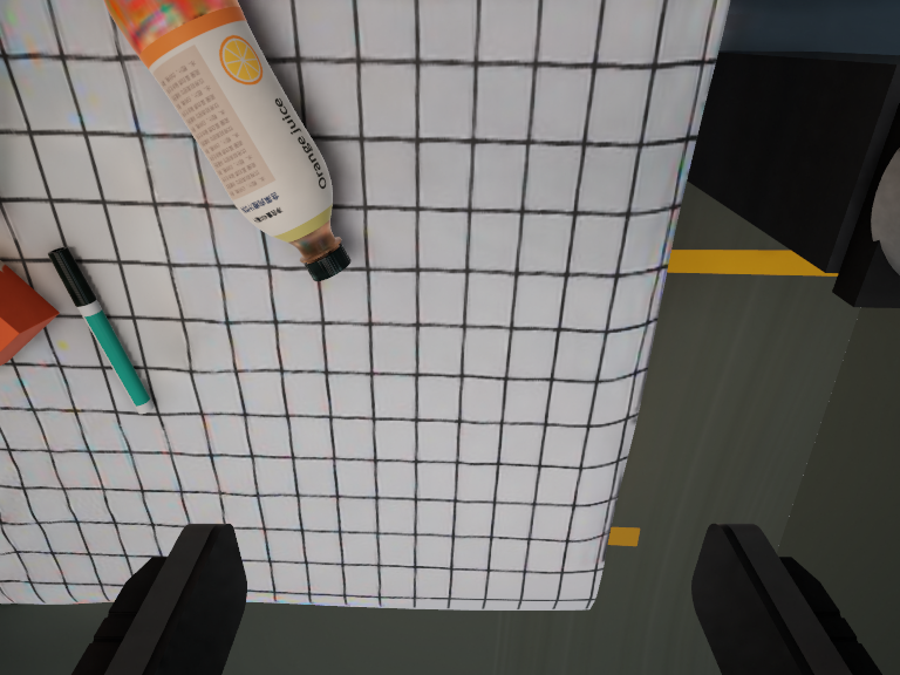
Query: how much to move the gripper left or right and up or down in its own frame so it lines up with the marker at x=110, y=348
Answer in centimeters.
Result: 27.6 left / 13.7 down
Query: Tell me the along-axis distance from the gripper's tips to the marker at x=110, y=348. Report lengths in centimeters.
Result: 31.4
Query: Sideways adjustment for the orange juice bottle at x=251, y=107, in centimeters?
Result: 11.7 left
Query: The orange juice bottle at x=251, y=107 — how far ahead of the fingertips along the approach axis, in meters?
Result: 0.266
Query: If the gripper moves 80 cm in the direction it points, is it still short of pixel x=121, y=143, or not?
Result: no
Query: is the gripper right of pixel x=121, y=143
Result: yes
